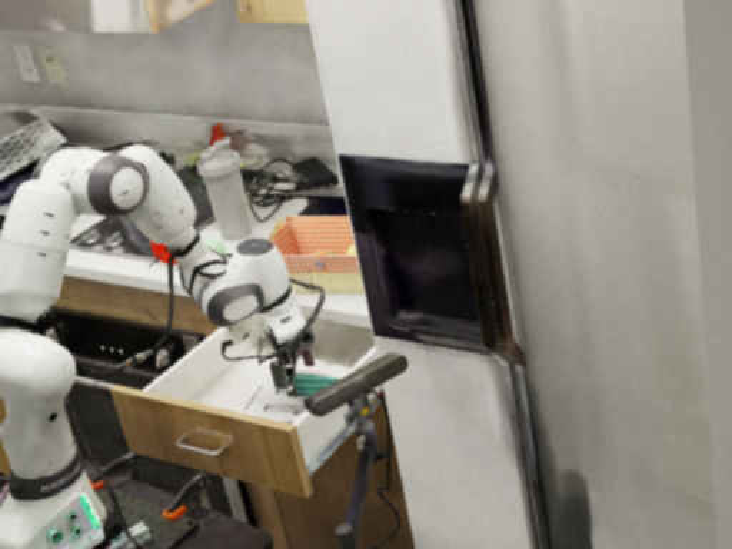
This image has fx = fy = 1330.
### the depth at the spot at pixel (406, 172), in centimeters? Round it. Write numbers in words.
two hundred eighteen centimetres

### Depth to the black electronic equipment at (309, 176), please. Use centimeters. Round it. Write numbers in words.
three hundred twenty-four centimetres

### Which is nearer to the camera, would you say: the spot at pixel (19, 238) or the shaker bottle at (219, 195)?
the spot at pixel (19, 238)

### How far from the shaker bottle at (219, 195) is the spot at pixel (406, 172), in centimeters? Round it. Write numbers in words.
ninety centimetres

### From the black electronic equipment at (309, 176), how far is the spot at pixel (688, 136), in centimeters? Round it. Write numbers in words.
one hundred forty-nine centimetres

